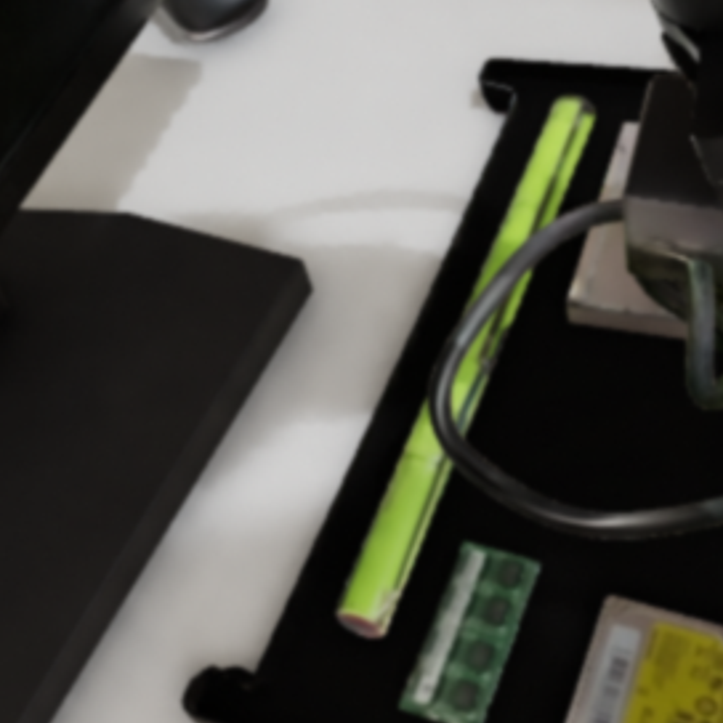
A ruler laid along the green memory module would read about 67 mm.
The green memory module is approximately 29 mm in width.
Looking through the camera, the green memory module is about 434 mm away.
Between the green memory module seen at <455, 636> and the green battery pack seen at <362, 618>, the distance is 33 mm.
